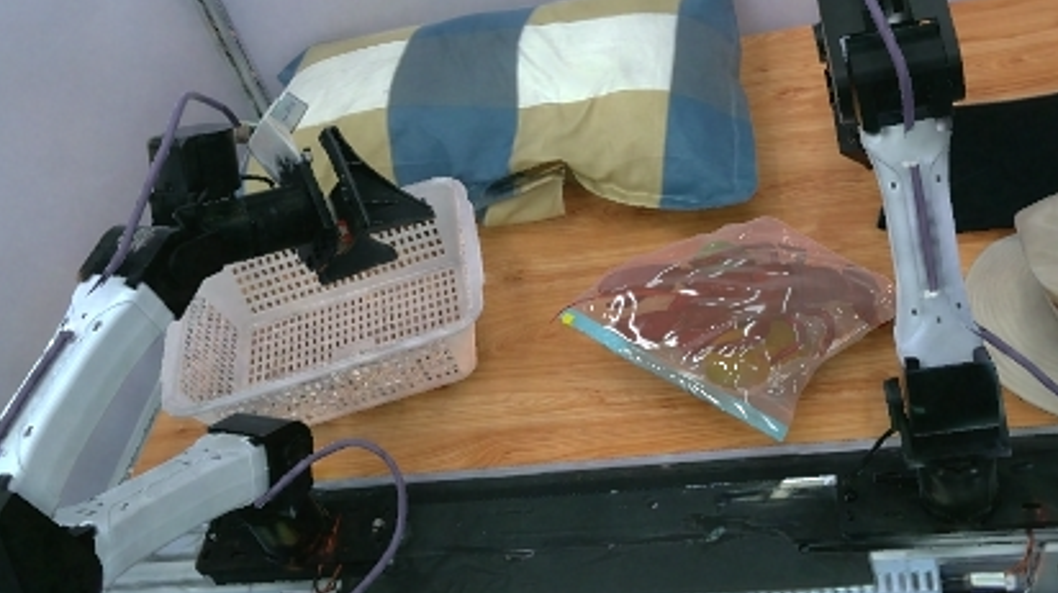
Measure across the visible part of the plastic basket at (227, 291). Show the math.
Actual size ≈ 35.8 cm
Opposite edges: (161, 366), (482, 268)
Size in pixels = sqrt((482 - 161)^2 + (366 - 268)^2) = 336 px
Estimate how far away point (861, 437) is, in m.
1.10
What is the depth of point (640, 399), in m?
1.21
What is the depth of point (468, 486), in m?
1.19
